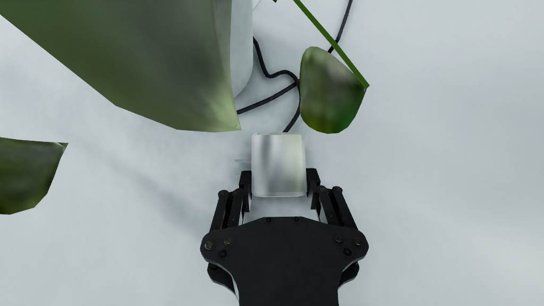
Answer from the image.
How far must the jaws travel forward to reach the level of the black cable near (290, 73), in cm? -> 9.2
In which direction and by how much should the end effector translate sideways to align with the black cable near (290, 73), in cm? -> right 1.6
